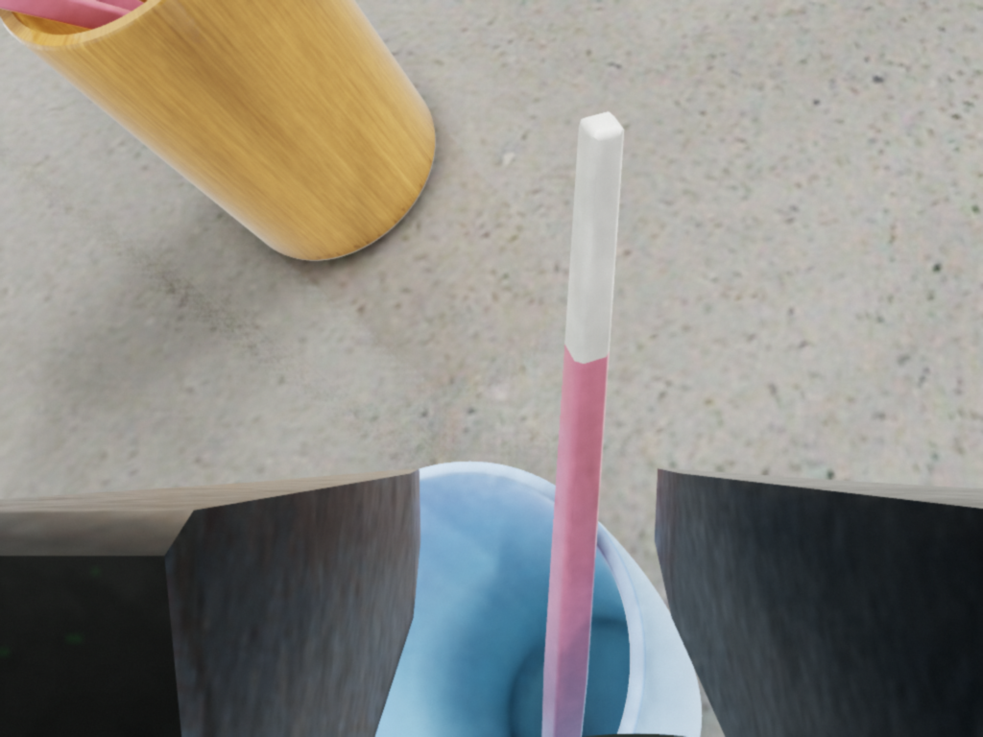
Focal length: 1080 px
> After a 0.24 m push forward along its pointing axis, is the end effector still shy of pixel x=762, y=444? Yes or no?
No.
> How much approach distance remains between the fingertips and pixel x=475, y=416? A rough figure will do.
Approximately 0.20 m.
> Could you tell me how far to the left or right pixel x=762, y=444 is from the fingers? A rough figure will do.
0.07 m right.
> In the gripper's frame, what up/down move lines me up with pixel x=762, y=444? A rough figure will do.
0.05 m down.
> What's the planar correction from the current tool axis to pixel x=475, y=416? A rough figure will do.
0.01 m left and 0.06 m down.
